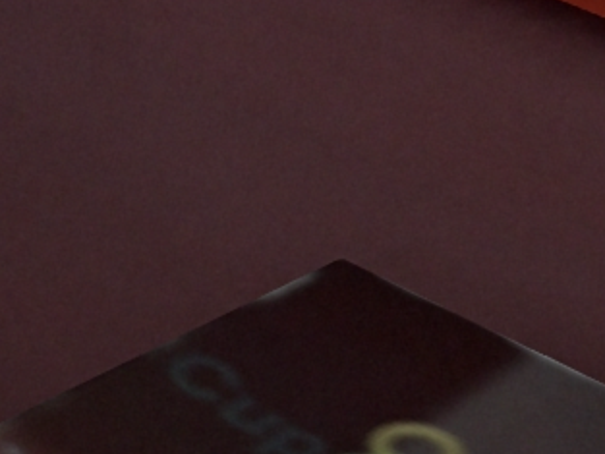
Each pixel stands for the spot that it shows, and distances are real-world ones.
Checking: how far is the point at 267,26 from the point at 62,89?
3.4 cm
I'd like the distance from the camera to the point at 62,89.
38.6 cm
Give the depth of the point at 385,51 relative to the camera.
35.8 cm
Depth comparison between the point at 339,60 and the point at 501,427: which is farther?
The point at 339,60
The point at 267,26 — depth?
36.6 cm
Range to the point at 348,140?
36.5 cm
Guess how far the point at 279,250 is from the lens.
37.5 cm
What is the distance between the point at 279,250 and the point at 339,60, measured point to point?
2.7 cm
